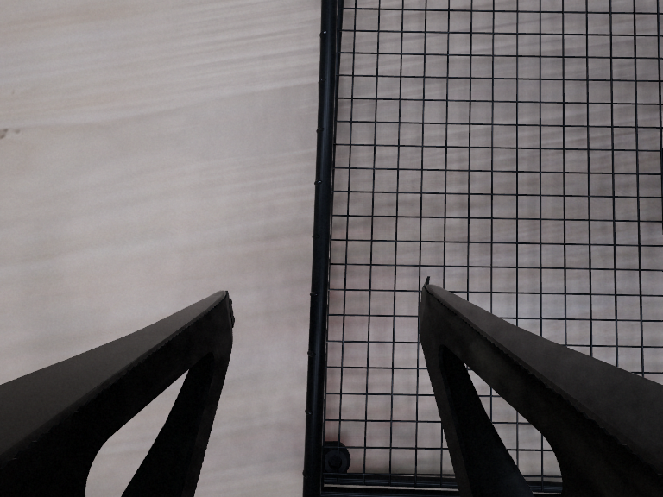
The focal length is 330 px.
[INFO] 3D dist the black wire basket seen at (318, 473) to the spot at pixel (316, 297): 1.5 inches
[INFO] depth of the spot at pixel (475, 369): 2.5 inches
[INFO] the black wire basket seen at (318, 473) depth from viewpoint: 2.8 inches
